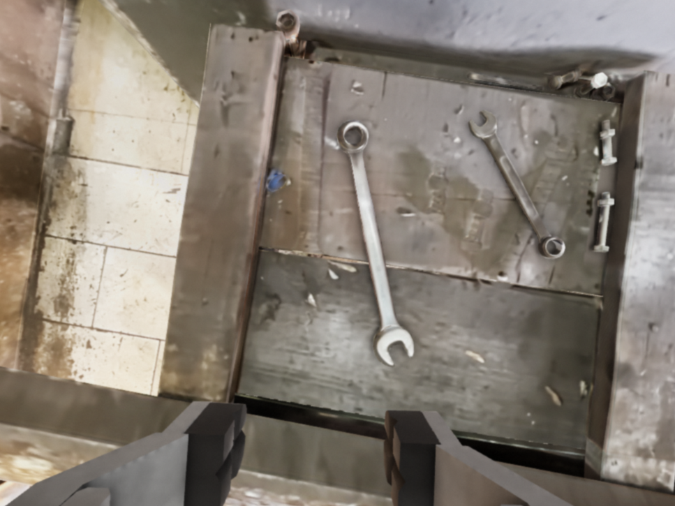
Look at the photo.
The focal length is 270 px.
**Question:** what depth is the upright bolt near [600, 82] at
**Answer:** 0.286m

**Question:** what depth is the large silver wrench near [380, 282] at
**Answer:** 0.275m

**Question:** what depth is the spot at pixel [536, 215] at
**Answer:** 0.281m

